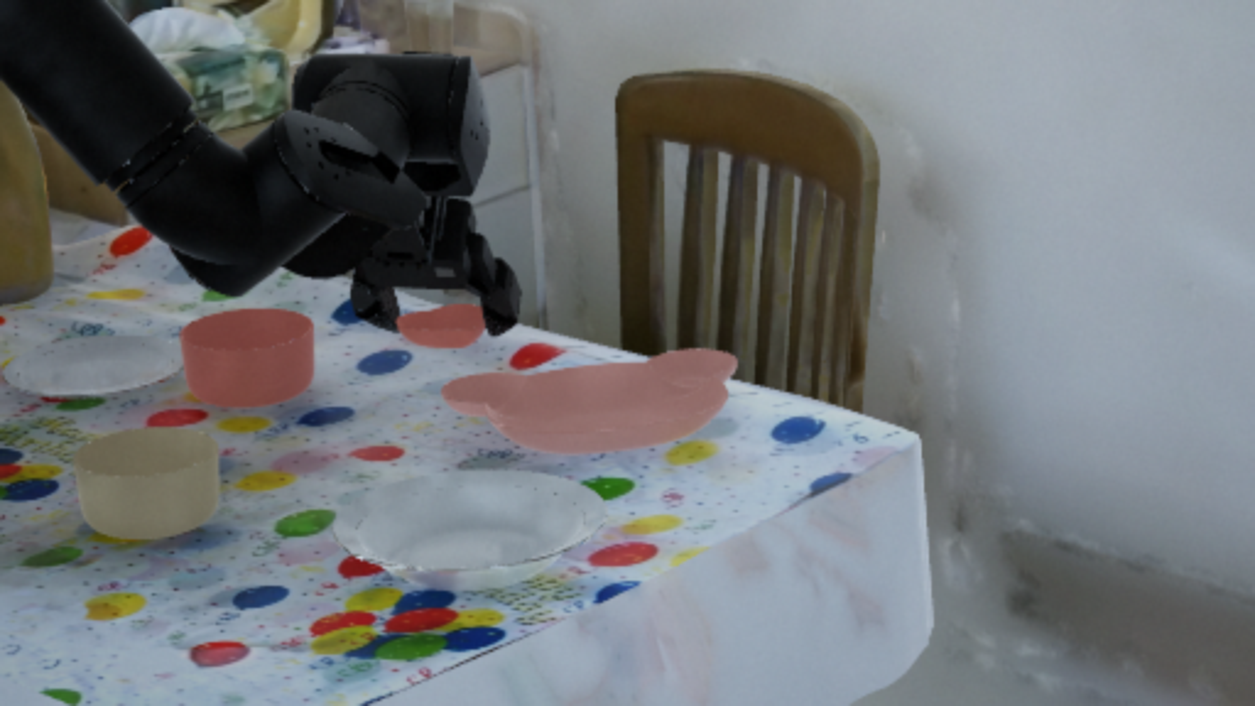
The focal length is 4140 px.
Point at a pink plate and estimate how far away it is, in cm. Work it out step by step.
Position in the image: (685, 405)
Edge pixels: (490, 419), (727, 391)
Apparent span = sqrt((727 - 490)^2 + (419 - 391)^2) = 239 px
Real span: about 18.5 cm
Depth = focal length * real span / apparent span = 4140 * 18.5 / 239 = 320.5 cm
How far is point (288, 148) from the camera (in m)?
2.672
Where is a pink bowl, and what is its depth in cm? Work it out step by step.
Position in the image: (214, 344)
Edge pixels: (181, 357), (313, 357)
Apparent span = 313 - 181 = 132 px
Real span: about 10.5 cm
Depth = focal length * real span / apparent span = 4140 * 10.5 / 132 = 329.3 cm
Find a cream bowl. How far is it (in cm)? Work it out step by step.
Position in the image: (165, 471)
Edge pixels: (76, 482), (218, 482)
Apparent span = 218 - 76 = 142 px
Real span: about 10.3 cm
Depth = focal length * real span / apparent span = 4140 * 10.3 / 142 = 300.3 cm
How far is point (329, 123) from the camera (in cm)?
273.8
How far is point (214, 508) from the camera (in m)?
3.067
